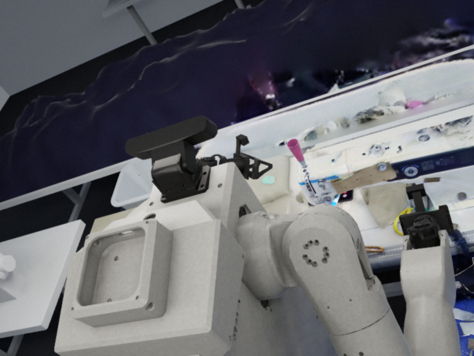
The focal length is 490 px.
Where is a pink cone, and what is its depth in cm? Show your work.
Pixel: (296, 151)
Edge pixels: (290, 139), (304, 160)
Size in pixels = √((304 − 290)² + (160 − 139)²) = 25 px
True size ≈ 8.0 cm
Distance from the camera = focal length × true size ÷ size in pixels = 490 × 8.0 ÷ 25 = 156.8 cm
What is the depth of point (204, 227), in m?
0.69
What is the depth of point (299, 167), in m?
1.55
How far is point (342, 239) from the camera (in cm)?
76.9
